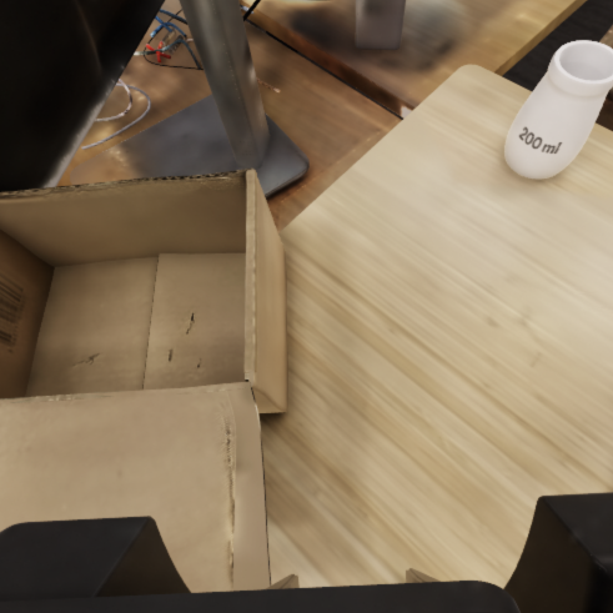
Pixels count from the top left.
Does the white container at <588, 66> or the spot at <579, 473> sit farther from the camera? The white container at <588, 66>.
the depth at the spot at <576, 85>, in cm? 29.9 cm.
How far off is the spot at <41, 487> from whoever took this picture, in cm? 21.4 cm.
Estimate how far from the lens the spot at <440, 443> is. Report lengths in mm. 287 mm.
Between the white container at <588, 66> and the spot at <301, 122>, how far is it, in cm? 36.0 cm.
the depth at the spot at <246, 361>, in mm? 221 mm.
